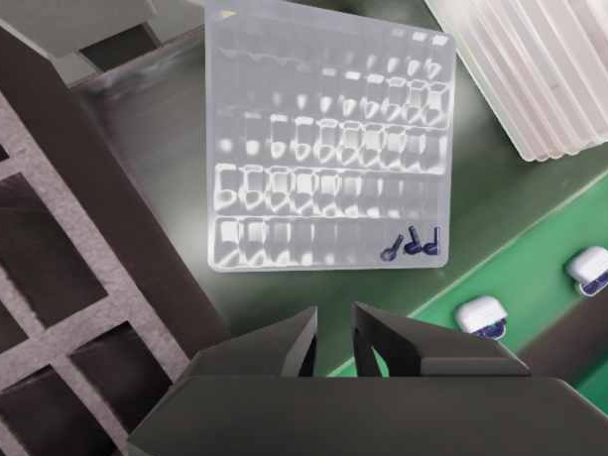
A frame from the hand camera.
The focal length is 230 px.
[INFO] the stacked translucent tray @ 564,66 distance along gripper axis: 13.7 cm.
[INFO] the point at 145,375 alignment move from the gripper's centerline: 15.6 cm left and 8.8 cm down.
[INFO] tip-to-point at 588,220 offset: 37.8 cm right, 2.0 cm up and 22.3 cm forward.
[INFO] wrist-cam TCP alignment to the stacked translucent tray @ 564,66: 22.1 cm right and 17.7 cm up.
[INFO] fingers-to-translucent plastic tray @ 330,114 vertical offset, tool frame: 14.3 cm up.
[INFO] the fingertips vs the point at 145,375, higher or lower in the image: Higher.
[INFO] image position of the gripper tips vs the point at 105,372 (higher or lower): Higher.
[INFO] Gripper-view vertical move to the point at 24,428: Down.
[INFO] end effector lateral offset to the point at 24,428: 20.2 cm left.
